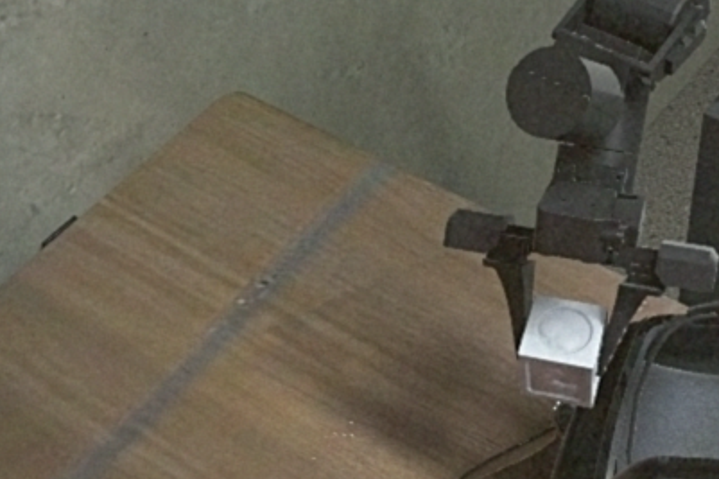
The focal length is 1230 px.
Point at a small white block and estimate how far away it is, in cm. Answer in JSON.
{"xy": [558, 363], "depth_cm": 84.4}
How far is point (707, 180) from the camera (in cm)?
133.8
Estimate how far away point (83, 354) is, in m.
1.113
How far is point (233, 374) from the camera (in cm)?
109.2
